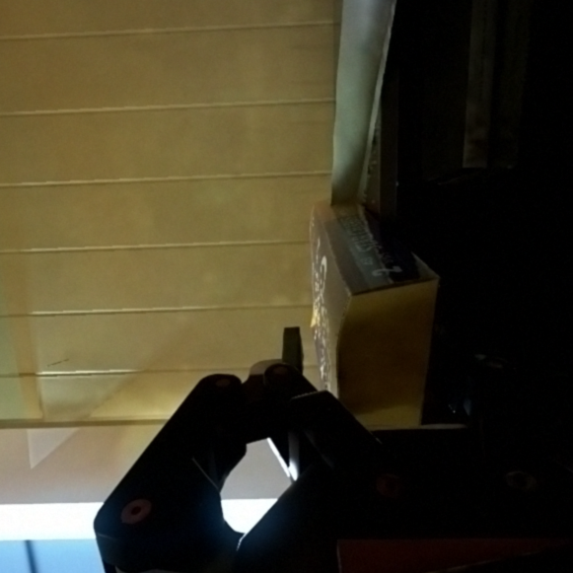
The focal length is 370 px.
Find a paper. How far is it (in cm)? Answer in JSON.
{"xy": [370, 7], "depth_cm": 15.0}
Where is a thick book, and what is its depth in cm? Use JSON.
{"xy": [390, 282], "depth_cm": 11.4}
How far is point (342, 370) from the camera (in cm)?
12.6
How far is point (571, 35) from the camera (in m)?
0.216
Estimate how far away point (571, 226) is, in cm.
22.0
